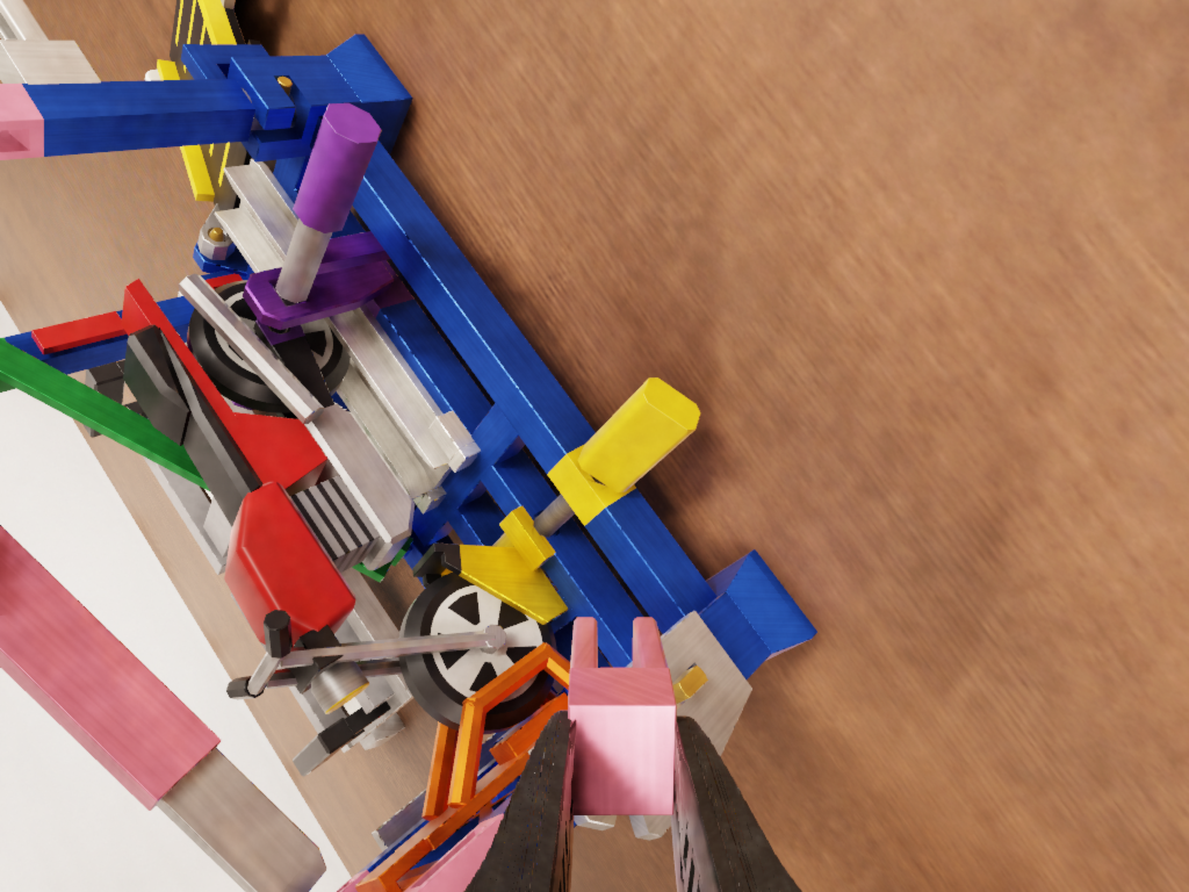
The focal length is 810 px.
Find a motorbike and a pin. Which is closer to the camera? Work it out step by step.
Motorbike: at (345, 515), depth ≈ 22.9 cm
Pin: at (670, 422), depth ≈ 19.5 cm
Compare the depths: 19.5 < 22.9
Closer: pin
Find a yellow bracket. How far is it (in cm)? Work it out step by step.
Pixel: (503, 566)
Opposite edges: (429, 549), (554, 588)
Size in the image = sqrt((554 - 429)^2 + (588 - 549)^2) = 131 px
Physical size ≈ 4.1 cm
Distance = focal length * physical size / size in the image = 810 * 4.1 / 131 = 25.4 cm
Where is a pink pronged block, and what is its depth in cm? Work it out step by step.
Pixel: (643, 732)
Opposite edges: (568, 716), (676, 716)
Size in the image = 676 - 568 = 108 px
Physical size ≈ 1.5 cm
Distance = focal length * physical size / size in the image = 810 * 1.5 / 108 = 11.2 cm
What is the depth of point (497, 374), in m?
0.226
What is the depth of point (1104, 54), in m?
0.138
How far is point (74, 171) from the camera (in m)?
0.452
